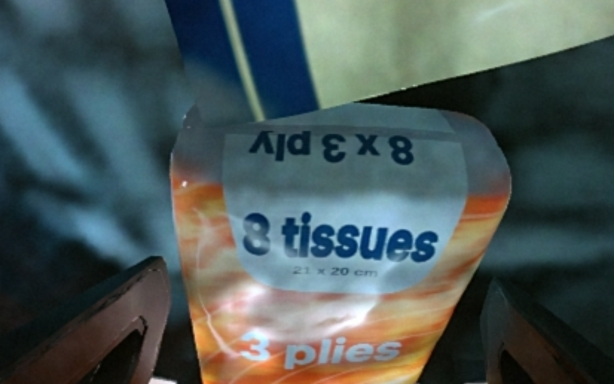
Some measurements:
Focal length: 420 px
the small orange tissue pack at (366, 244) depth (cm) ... 6.6
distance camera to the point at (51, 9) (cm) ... 7.3
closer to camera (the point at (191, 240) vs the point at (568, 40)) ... point at (568, 40)
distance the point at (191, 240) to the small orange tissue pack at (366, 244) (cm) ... 2.7
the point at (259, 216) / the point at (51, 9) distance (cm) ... 5.1
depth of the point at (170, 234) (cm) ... 11.2
